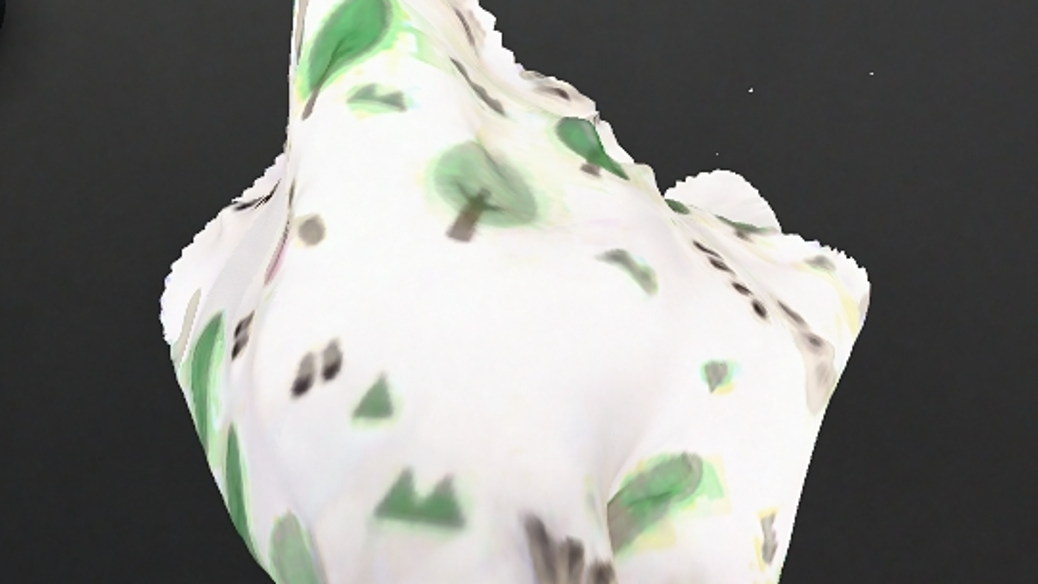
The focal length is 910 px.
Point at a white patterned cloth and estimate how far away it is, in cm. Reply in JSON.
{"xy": [631, 393], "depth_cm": 8.8}
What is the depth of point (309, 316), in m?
0.091
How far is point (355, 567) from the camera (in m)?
0.075
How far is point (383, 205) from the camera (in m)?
0.095
